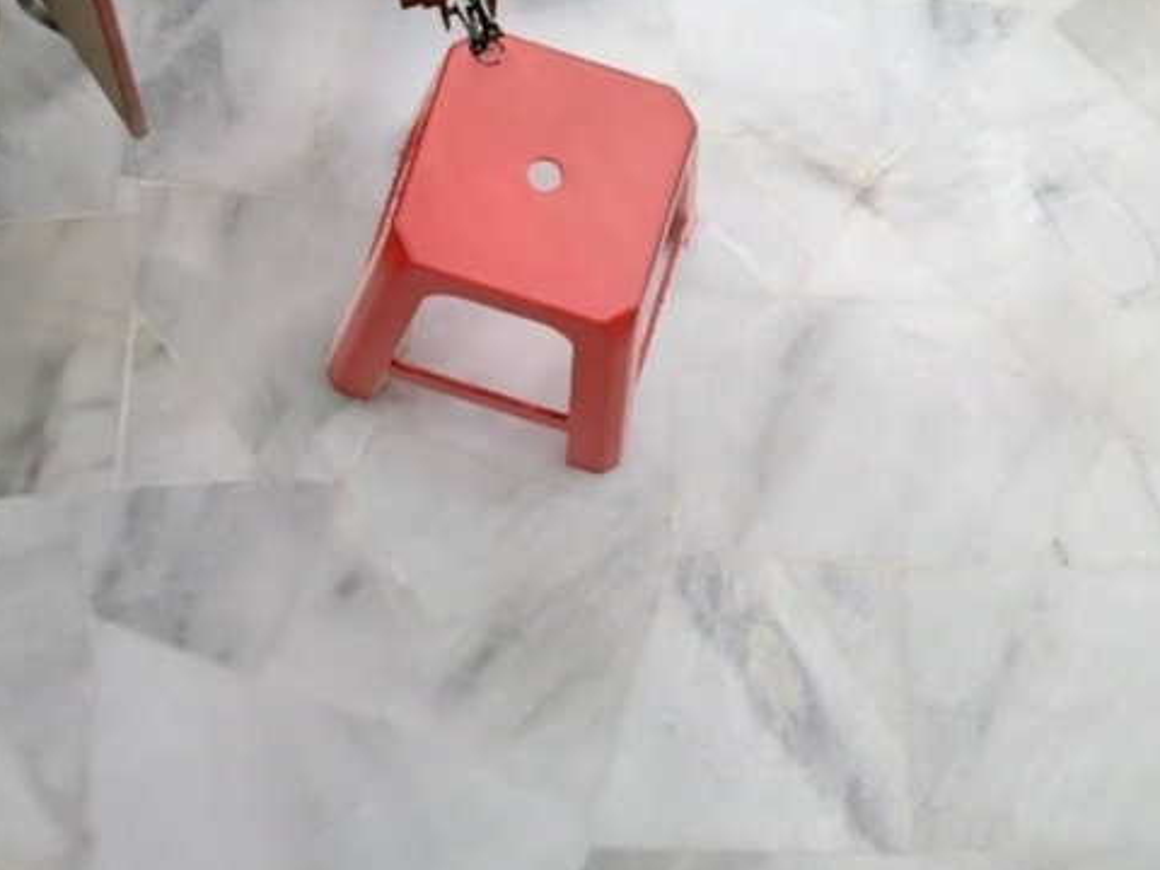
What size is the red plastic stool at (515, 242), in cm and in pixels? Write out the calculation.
Actual size ≈ 33.4 cm
Edge pixels: (384, 201), (666, 290)
Apparent size = √((666 − 384)² + (290 − 201)²) = 296 px
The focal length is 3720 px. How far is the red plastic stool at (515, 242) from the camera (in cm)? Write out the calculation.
Depth = focal length × actual size ÷ apparent size = 3720 × 33.4 ÷ 296 = 419.8 cm
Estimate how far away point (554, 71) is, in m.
3.939
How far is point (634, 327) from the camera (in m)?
3.910
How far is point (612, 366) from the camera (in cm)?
397.1
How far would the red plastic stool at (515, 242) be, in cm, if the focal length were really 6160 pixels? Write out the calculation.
Depth = focal length × actual size ÷ apparent size = 6160 × 33.4 ÷ 296 = 695.1 cm
